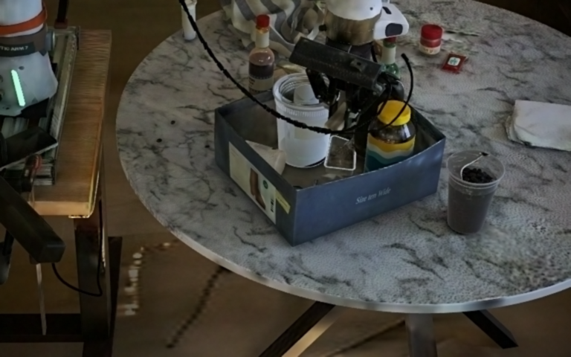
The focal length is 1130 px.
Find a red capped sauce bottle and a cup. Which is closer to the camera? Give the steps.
Red capped sauce bottle: pixel (259, 65), depth ≈ 212.4 cm
Cup: pixel (475, 212), depth ≈ 185.2 cm
Compare the depths: 185.2 < 212.4
Answer: cup
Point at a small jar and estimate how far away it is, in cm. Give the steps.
Position in the image: (433, 36)
Edge pixels: (428, 56), (432, 24)
Size in the image = √((432 − 428)² + (56 − 24)²) = 32 px
True size ≈ 6.6 cm
Depth = focal length × true size / size in the image = 1130 × 6.6 / 32 = 233.1 cm
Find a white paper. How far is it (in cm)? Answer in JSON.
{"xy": [550, 133], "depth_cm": 212.1}
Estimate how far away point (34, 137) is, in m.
2.035
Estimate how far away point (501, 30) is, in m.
2.442
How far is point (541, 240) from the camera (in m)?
1.883
